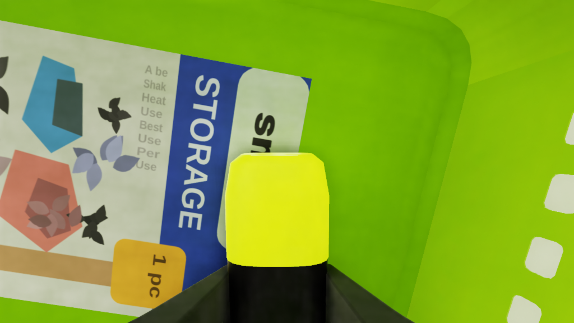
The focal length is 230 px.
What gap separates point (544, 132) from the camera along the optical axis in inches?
1.91

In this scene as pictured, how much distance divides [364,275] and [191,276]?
0.197 feet

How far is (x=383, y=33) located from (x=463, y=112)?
0.033 m

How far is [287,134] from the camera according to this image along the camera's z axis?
0.236ft

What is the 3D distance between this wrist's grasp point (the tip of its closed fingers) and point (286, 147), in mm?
42

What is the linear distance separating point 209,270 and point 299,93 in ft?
0.217

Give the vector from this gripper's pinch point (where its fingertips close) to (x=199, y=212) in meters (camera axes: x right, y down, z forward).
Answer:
(-0.027, -0.020, 0.007)

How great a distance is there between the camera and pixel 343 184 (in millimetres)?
75

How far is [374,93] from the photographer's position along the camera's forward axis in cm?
7.1

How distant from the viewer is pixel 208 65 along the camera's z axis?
0.069 m

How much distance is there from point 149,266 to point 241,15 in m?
0.087

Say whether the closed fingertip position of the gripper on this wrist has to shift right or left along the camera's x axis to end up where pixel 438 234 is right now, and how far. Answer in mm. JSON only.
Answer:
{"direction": "right", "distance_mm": 49}

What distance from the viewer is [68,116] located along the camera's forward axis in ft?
0.231

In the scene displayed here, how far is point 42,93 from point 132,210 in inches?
1.74

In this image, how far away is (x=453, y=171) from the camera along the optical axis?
0.219ft

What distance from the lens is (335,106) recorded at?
0.235 feet

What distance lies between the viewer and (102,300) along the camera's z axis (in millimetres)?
78

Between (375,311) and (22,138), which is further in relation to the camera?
(22,138)

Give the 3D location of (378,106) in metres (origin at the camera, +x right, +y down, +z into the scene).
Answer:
(0.029, -0.017, 0.072)

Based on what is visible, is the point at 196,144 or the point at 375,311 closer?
the point at 375,311

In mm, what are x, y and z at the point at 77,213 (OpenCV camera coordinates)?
(-69, 17, 74)

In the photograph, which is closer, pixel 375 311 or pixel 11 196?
pixel 375 311

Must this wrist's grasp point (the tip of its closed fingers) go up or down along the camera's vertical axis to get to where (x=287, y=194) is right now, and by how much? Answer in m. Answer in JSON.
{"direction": "up", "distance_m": 0.029}

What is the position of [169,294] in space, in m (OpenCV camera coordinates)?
(-0.041, 0.046, 0.078)

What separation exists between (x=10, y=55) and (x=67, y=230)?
0.184 feet
